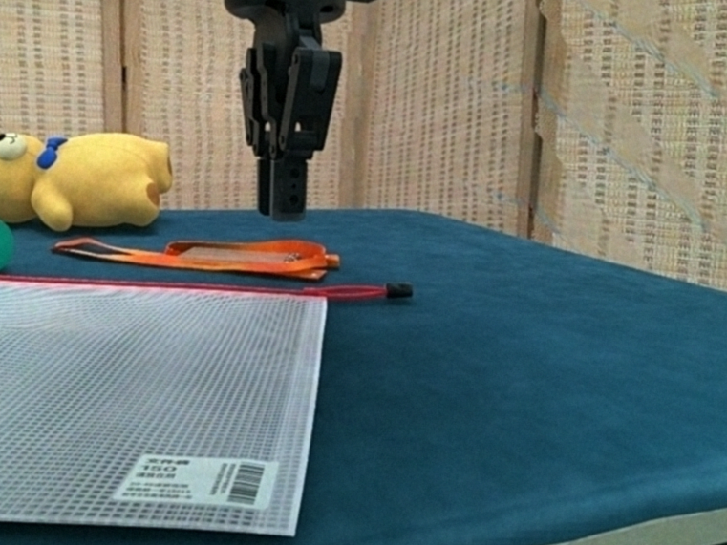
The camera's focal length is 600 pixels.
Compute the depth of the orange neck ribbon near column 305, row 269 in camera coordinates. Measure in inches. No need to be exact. 18 inches.
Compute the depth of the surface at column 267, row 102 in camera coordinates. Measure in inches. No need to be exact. 14 inches.
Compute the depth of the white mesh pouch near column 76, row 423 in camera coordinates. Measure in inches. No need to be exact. 8 inches.
